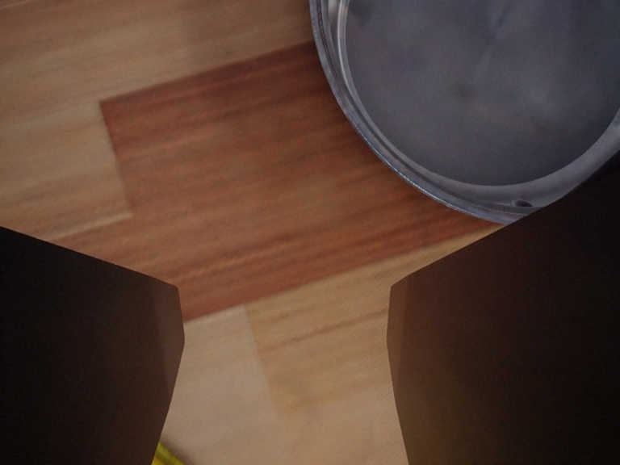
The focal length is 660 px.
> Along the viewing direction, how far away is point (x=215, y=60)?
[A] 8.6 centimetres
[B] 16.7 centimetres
[B]
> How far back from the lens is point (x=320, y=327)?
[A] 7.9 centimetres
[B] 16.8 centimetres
[B]
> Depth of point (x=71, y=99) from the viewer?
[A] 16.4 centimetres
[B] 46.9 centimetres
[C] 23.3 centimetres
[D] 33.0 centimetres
[A]
